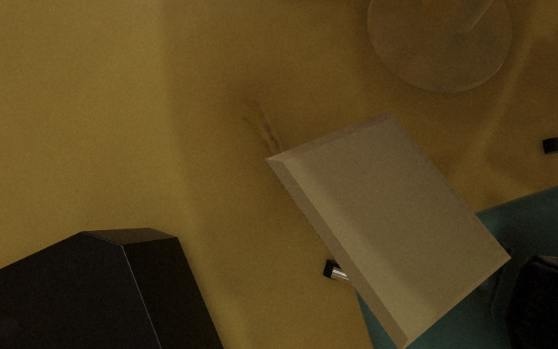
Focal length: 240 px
straight-line distance the light tan block located at x=345, y=201 to the surface at x=430, y=56 (cm): 86.2
farther target (the surface at x=504, y=333, the light tan block located at x=345, y=201): surface at x=504, y=333
dist the surface at x=360, y=270 to the surface at x=487, y=5 (cm): 94.5
the surface at x=198, y=293 depth (cm): 69.0
farther object (the surface at x=434, y=340 | the surface at x=487, y=5): surface at x=487, y=5
distance from camera to the surface at x=358, y=259 (cm): 13.6
farthest of the surface at x=430, y=56 and the surface at x=360, y=270: surface at x=430, y=56
real distance the surface at x=504, y=333 to the surface at x=434, y=340 (cm): 11.5
